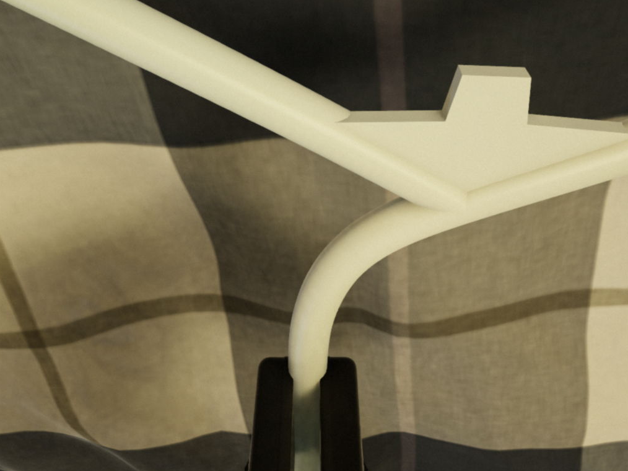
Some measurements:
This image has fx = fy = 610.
Between the spot at column 601, row 194 and the white hanger @ column 508, row 145, the more distant from the lens is the spot at column 601, row 194.
The distance between the lens and the spot at column 94, row 470 is 31.8 centimeters.
Looking at the spot at column 288, row 447 and the spot at column 446, row 13, the one further back is the spot at column 446, row 13.
Measured in 3D, the distance from the spot at column 79, row 260 to the white hanger @ column 508, row 145 is 17.7 centimeters.
Seen from the camera, of the spot at column 514, row 11 and the spot at column 73, row 395 the further one is the spot at column 73, row 395.
Measured from the camera, the spot at column 79, row 260 is 21.5 centimeters away.
The spot at column 94, row 470 lies at a distance from the spot at column 73, row 395 of about 10.0 centimeters.
